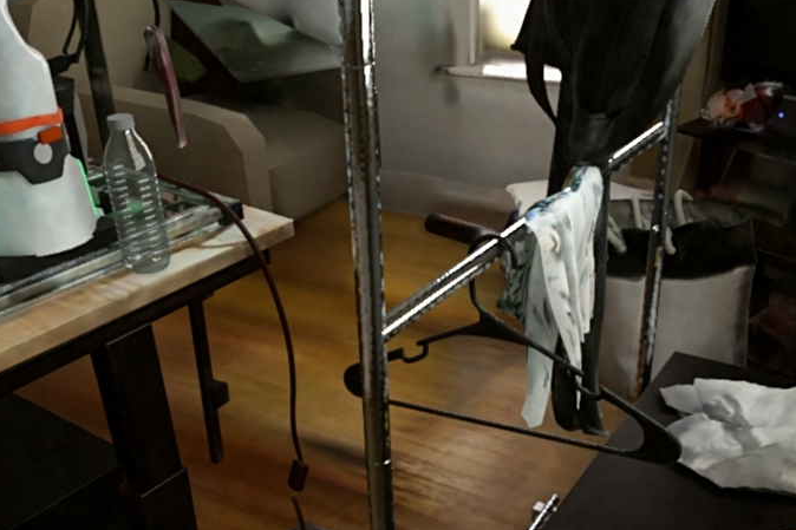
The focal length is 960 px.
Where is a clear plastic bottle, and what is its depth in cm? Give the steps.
Pixel: (121, 157)
Edges: (121, 129), (150, 273)
Apparent span = √((150 - 121)² + (273 - 129)²) = 147 px
Actual span ≈ 18.3 cm
Distance from the camera = focal length · actual span / apparent span = 960 · 18.3 / 147 = 119.5 cm
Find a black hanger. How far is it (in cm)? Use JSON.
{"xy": [661, 446], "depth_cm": 98.2}
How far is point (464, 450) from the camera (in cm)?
214.6
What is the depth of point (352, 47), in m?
0.674
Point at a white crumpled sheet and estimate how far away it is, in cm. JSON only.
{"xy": [721, 418], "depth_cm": 140.7}
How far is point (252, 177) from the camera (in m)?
2.784
